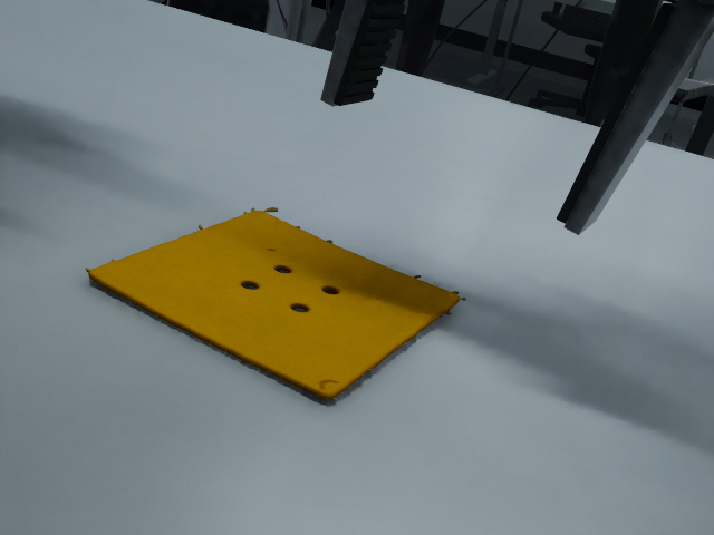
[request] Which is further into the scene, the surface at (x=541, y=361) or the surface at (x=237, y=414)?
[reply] surface at (x=541, y=361)
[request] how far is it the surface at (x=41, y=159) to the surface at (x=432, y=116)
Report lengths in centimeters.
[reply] 30
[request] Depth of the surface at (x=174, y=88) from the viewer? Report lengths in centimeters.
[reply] 51
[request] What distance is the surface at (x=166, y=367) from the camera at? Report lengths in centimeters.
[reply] 24
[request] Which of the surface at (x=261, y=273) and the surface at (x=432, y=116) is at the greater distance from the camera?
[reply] surface at (x=432, y=116)
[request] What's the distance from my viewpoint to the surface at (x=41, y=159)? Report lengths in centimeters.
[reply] 36
